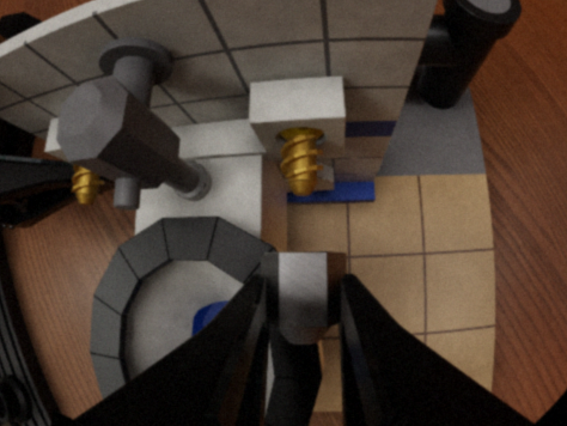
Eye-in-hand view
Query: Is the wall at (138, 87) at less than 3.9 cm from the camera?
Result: No.
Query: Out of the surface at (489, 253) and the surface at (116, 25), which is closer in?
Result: The surface at (116, 25).
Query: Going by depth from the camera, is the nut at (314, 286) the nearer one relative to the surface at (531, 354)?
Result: Yes.
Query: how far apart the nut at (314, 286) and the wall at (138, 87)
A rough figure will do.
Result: 7 cm.
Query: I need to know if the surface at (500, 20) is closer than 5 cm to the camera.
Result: No.
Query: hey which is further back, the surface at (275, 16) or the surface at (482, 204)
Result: The surface at (482, 204).
